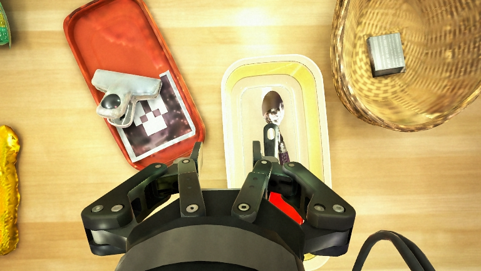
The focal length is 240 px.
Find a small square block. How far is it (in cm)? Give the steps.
Pixel: (380, 59)
Opposite edges: (382, 35), (389, 75)
Apparent span = √((389 - 382)² + (75 - 35)²) = 41 px
Real span ≈ 5.1 cm
Distance = focal length × real span / apparent span = 240 × 5.1 / 41 = 29.9 cm
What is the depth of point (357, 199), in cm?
33.1
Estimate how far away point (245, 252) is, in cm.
6.7
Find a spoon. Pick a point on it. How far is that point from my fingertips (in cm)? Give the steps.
Where the fingertips would meet: pixel (228, 150), depth ≈ 21.5 cm
Spoon: pixel (275, 114), depth ≈ 32.1 cm
Forward = object depth - fingertip depth = 32.1 - 21.5 = 10.6 cm
Right of the fingertips ≈ 5.8 cm
Down from the fingertips ≈ -4.2 cm
Total distance = √(forward² + right² + down²) = √(10.6² + 5.8² + (-4.2)²) = 12.8 cm
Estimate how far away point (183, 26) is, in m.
0.324
